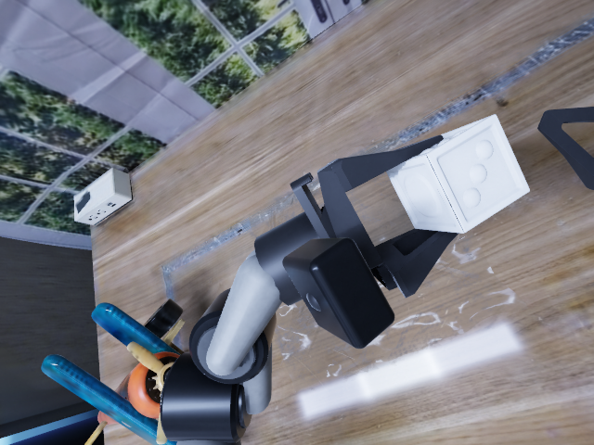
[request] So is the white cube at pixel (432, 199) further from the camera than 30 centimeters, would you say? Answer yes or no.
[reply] no
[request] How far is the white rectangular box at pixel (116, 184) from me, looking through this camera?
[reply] 68 centimeters
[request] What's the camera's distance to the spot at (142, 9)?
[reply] 44 centimeters
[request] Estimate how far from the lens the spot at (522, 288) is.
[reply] 36 centimeters
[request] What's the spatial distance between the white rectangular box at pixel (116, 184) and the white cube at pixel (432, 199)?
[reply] 69 centimeters
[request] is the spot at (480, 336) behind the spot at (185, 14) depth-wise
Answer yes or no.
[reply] no
